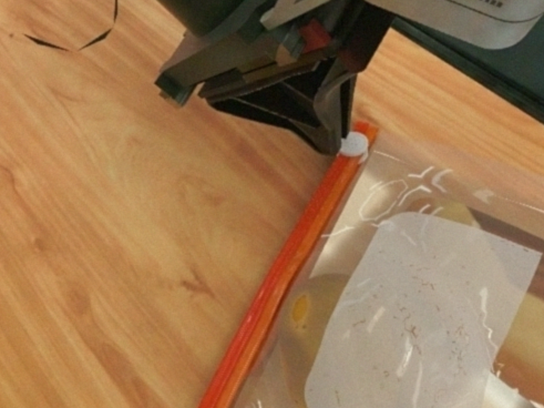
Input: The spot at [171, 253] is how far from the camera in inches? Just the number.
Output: 10.0
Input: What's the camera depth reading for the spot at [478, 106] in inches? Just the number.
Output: 10.1
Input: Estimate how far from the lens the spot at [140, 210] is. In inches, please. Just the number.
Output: 10.6
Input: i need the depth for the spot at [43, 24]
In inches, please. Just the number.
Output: 13.3
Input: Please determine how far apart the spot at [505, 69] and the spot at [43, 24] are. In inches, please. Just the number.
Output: 13.0
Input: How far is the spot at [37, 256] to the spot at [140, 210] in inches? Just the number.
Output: 2.9
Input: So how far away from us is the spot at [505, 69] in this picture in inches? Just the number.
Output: 10.3
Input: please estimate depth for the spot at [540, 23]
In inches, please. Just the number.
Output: 10.5
